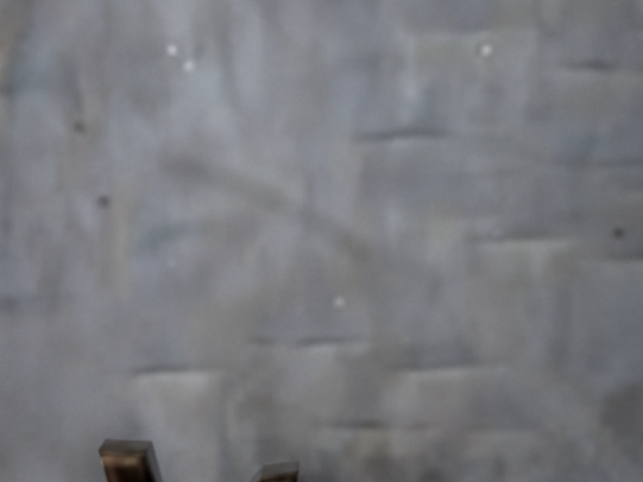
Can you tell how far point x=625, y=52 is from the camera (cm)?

About 17.4 centimeters.

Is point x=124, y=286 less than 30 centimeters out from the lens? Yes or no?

Yes.

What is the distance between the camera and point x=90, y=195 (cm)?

About 17.5 centimeters.

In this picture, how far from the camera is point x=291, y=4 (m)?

About 0.171 meters.

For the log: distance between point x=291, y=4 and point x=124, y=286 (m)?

About 0.065 meters.

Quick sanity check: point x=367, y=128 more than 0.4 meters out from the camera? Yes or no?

No.

